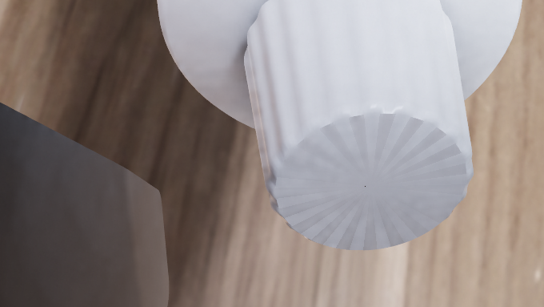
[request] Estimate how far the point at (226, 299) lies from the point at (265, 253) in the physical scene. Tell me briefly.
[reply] ~1.4 cm
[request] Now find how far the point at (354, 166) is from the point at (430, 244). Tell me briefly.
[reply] About 17.4 cm apart.
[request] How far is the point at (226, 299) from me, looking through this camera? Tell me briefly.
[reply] 22.8 cm or so.
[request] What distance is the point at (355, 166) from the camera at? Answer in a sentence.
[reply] The depth is 7.4 cm.
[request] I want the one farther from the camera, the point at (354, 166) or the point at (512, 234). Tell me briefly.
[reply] the point at (512, 234)
